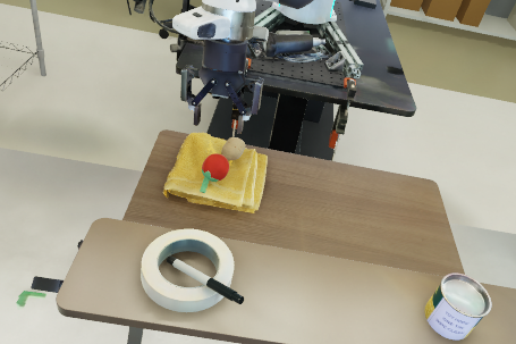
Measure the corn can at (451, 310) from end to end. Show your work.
Real size: about 8.5 cm
Edge pixels: (434, 330), (478, 281)
Size in the image = sqrt((478 - 434)^2 + (330 - 281)^2) = 66 px
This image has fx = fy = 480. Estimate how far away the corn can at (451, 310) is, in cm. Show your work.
Distance = focal length * real size / size in the image = 480 * 8.5 / 66 = 61.8 cm
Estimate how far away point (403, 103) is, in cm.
119.0
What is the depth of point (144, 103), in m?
2.322
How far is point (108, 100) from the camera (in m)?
2.287
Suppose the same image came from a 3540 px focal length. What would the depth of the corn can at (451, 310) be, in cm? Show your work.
Distance = focal length * real size / size in the image = 3540 * 8.5 / 66 = 455.9 cm
